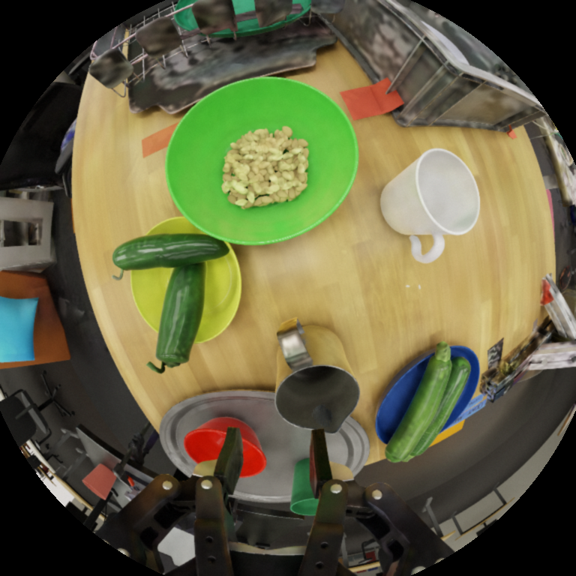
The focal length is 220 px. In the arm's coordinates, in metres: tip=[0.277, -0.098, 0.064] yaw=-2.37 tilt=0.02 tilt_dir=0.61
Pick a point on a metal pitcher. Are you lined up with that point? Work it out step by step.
Metal pitcher: pixel (329, 379)
Spot straight below the gripper: (283, 351)
Gap right in the image ~ 0.053 m
Gap up in the image ~ -0.031 m
Image right, in the arm's axes = (cos(yaw), sin(yaw)) = (cos(-2.37), sin(-2.37)) = (-0.717, -0.697)
Image up, in the arm's axes = (-sin(yaw), cos(yaw)) = (0.697, -0.717)
Move = gap right * image right + gap up * image up = 0.053 * (-0.717, -0.697) + (-0.031) * (0.697, -0.717) = (-0.060, -0.015) m
Target = tip + move = (0.277, -0.098) + (-0.060, -0.015) = (0.217, -0.113) m
Length of the move = sqrt((-0.060)**2 + (-0.015)**2) = 0.062 m
Lined up (within 0.02 m)? 0.062 >= 0.02, so no
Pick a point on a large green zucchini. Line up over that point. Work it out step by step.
Large green zucchini: pixel (433, 392)
Spot straight below the gripper: (283, 351)
Gap right in the image ~ 0.180 m
Gap up in the image ~ -0.045 m
Image right, in the arm's axes = (cos(yaw), sin(yaw)) = (cos(-2.37), sin(-2.37)) = (-0.717, -0.697)
Image up, in the arm's axes = (-sin(yaw), cos(yaw)) = (0.697, -0.717)
Move = gap right * image right + gap up * image up = 0.180 * (-0.717, -0.697) + (-0.045) * (0.697, -0.717) = (-0.160, -0.093) m
Target = tip + move = (0.277, -0.098) + (-0.160, -0.093) = (0.117, -0.191) m
Length of the move = sqrt((-0.160)**2 + (-0.093)**2) = 0.185 m
Lined up before moving (within 0.02 m)? 0.185 >= 0.02, so no
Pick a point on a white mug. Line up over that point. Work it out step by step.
White mug: pixel (428, 184)
Spot straight below the gripper: (283, 351)
Gap right in the image ~ 0.154 m
Gap up in the image ~ 0.190 m
Image right, in the arm's axes = (cos(yaw), sin(yaw)) = (cos(-2.37), sin(-2.37)) = (-0.717, -0.697)
Image up, in the arm's axes = (-sin(yaw), cos(yaw)) = (0.697, -0.717)
Move = gap right * image right + gap up * image up = 0.154 * (-0.717, -0.697) + 0.190 * (0.697, -0.717) = (0.022, -0.244) m
Target = tip + move = (0.277, -0.098) + (0.022, -0.244) = (0.299, -0.342) m
Length of the move = sqrt(0.022**2 + (-0.244)**2) = 0.245 m
Lined up before moving (within 0.02 m)? 0.245 >= 0.02, so no
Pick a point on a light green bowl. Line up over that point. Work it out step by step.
Light green bowl: pixel (226, 118)
Spot straight below the gripper: (283, 351)
Gap right in the image ~ -0.056 m
Gap up in the image ~ 0.248 m
Image right, in the arm's axes = (cos(yaw), sin(yaw)) = (cos(-2.37), sin(-2.37)) = (-0.717, -0.697)
Image up, in the arm's axes = (-sin(yaw), cos(yaw)) = (0.697, -0.717)
Move = gap right * image right + gap up * image up = -0.056 * (-0.717, -0.697) + 0.248 * (0.697, -0.717) = (0.213, -0.139) m
Target = tip + move = (0.277, -0.098) + (0.213, -0.139) = (0.490, -0.237) m
Length of the move = sqrt(0.213**2 + (-0.139)**2) = 0.254 m
Lined up before moving (within 0.02 m)? 0.254 >= 0.02, so no
